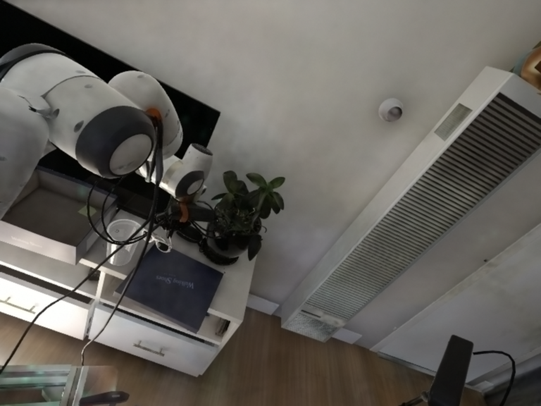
Q: Would you say the spot at (244,323) is behind the spot at (425,134), depth-wise, from the camera's view?
(A) No
(B) Yes
A: B
Q: How far does the potted plant located at (234,238) lie from the point of view of this shot?
(A) 1130 millimeters
(B) 697 millimeters
A: A
Q: Quick check: how far is the spot at (406,211) from the potted plant located at (234,238)?
(A) 748 millimeters
(B) 1097 millimeters
A: A
Q: depth from camera for the spot at (207,24)
(A) 472 millimeters
(B) 1027 millimeters
A: B
Q: Out of the spot at (406,211) and the spot at (275,201), which one is the farther away?
(A) the spot at (275,201)
(B) the spot at (406,211)
A: B
Q: Give the depth of the spot at (309,14) relative to the camera.
(A) 990 millimeters
(B) 564 millimeters
A: A
Q: Estimate the distance between the camera and the spot at (523,114).
(A) 395 millimeters
(B) 621 millimeters
(C) 977 millimeters
A: C
